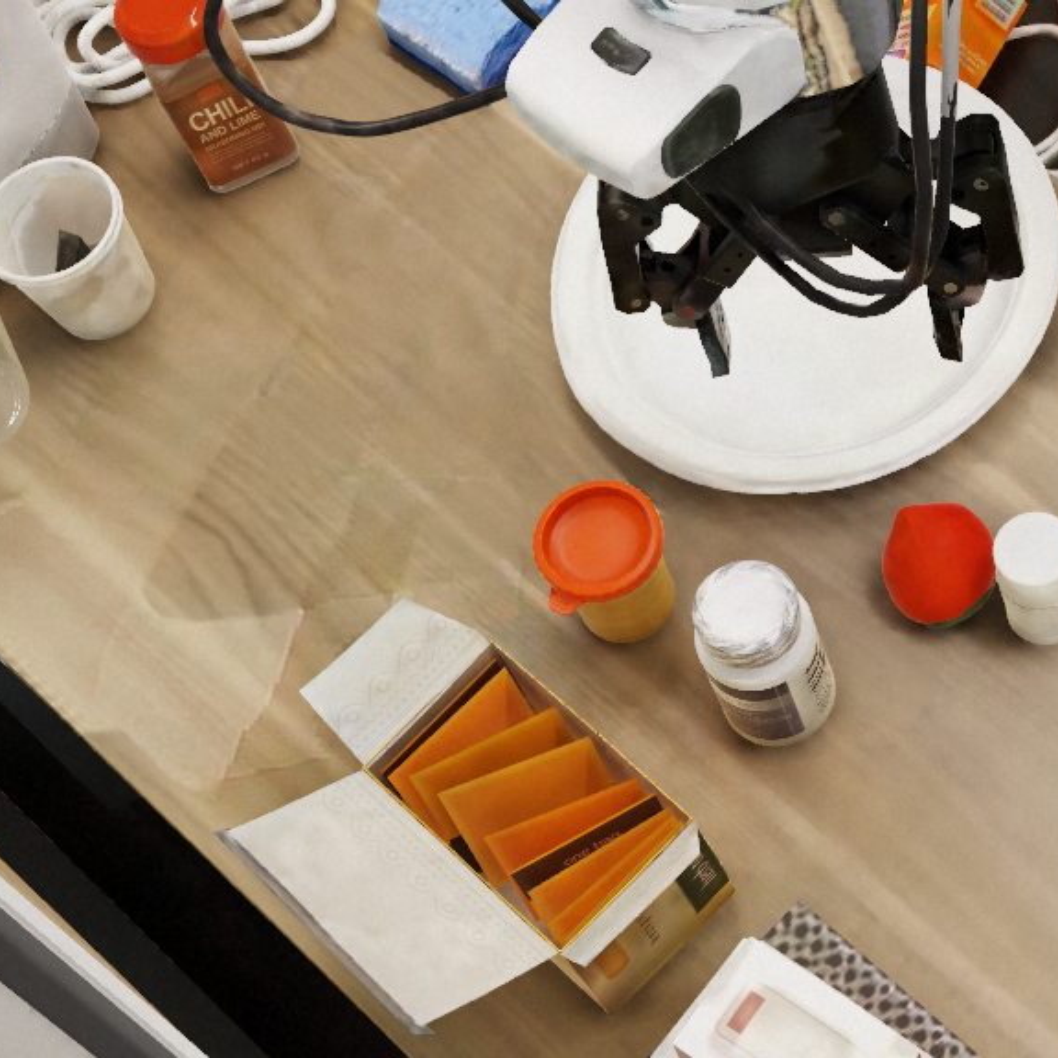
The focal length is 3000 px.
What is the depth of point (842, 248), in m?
1.051
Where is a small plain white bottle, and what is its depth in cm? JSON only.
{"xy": [1040, 629], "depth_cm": 117.6}
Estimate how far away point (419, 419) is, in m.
1.276
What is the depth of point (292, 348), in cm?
130.2
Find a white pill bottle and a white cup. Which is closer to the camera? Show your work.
White pill bottle: at (785, 713), depth ≈ 115.7 cm
White cup: at (30, 221), depth ≈ 130.3 cm
Compare the depths: 115.7 < 130.3
Answer: white pill bottle
